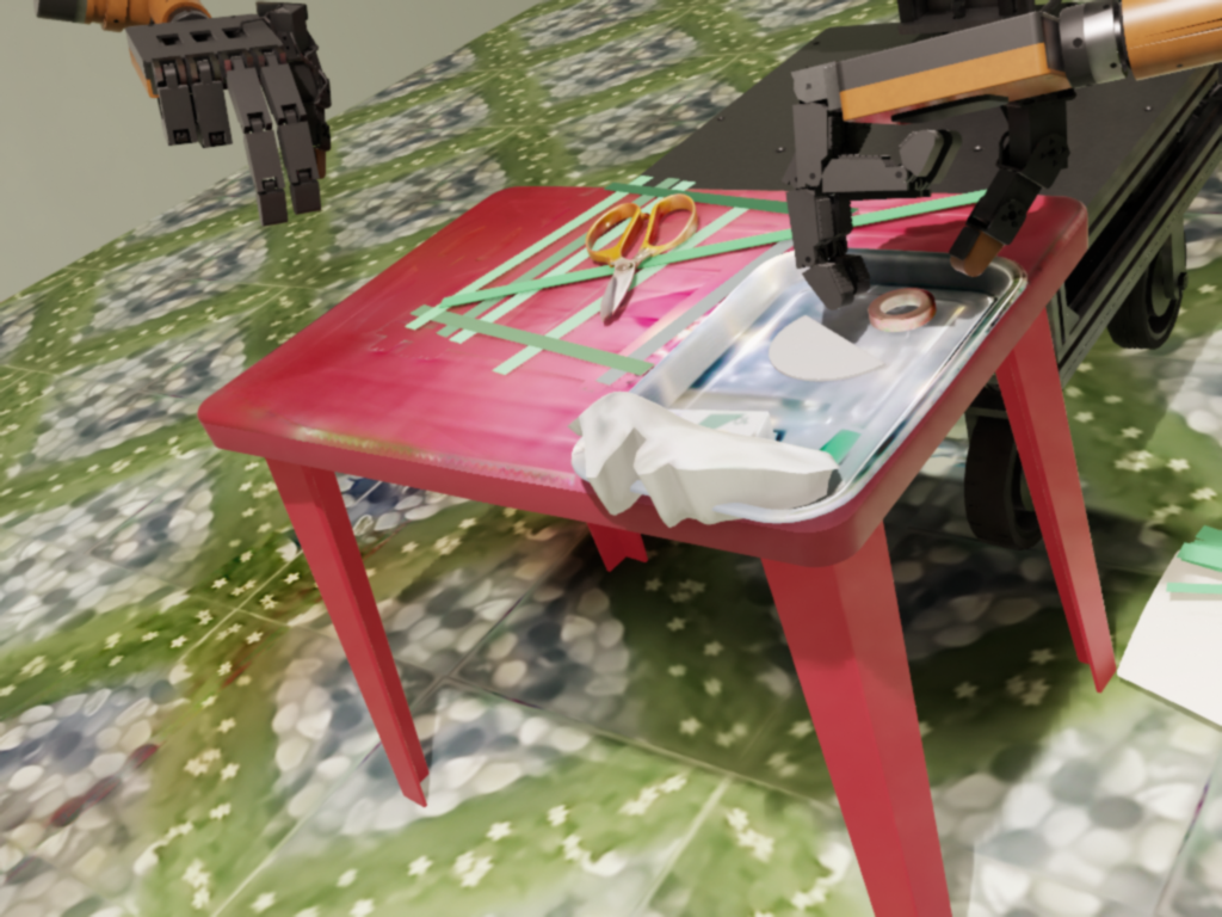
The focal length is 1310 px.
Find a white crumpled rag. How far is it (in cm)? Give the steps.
Location: (618, 454)
Opposite edges: (584, 442), (796, 506)
Span in the image = √((796 - 584)² + (506 - 442)²) = 221 px
True span ≈ 13.0 cm
Depth = focal length · true span / span in the image = 1310 · 13.0 / 221 = 77.1 cm
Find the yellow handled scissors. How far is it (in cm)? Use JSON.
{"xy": [612, 293], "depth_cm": 103.7}
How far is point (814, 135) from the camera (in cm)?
77.4
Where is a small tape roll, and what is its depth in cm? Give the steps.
Location: (924, 296)
Opposite edges: (868, 315), (935, 304)
Span in the image = √((935 - 868)² + (315 - 304)²) = 68 px
True span ≈ 4.5 cm
Depth = focal length · true span / span in the image = 1310 · 4.5 / 68 = 86.7 cm
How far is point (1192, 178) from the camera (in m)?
1.38
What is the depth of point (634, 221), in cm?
113.3
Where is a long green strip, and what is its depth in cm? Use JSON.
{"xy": [497, 290], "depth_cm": 112.1}
